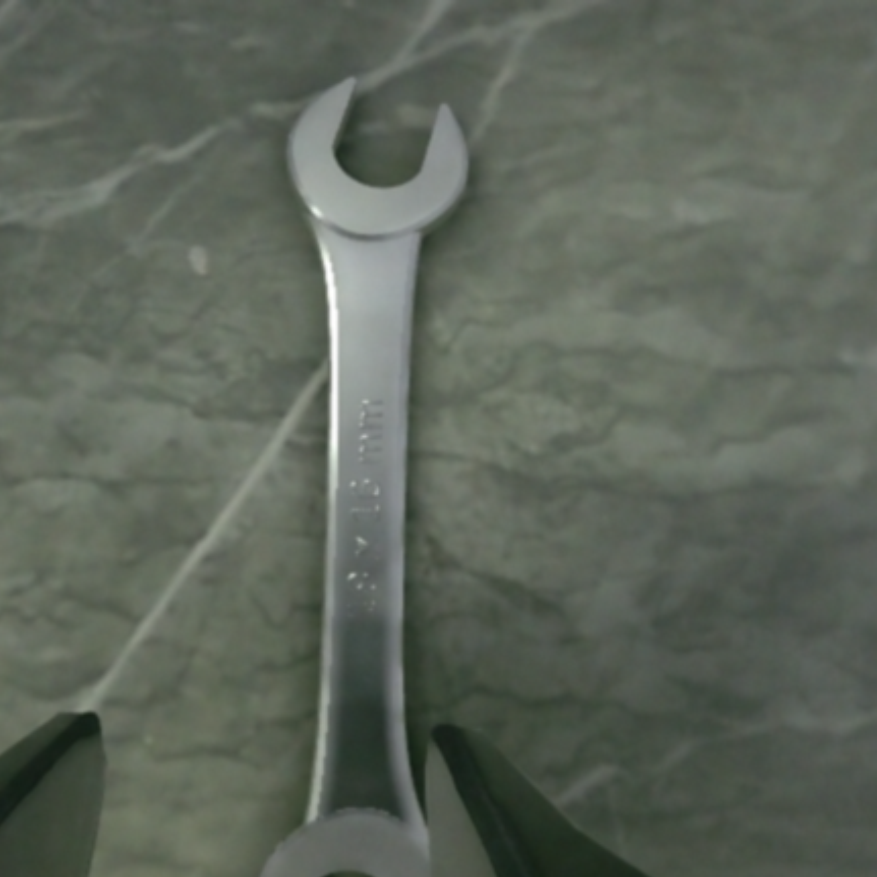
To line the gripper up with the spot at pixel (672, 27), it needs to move 0.08 meters to the right.
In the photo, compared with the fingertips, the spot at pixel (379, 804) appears lower.
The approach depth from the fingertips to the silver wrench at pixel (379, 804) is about 0.02 meters.
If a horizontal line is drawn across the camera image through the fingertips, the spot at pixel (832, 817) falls below it.
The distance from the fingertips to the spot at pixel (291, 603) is 0.07 meters.
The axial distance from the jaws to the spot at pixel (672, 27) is 0.16 meters.
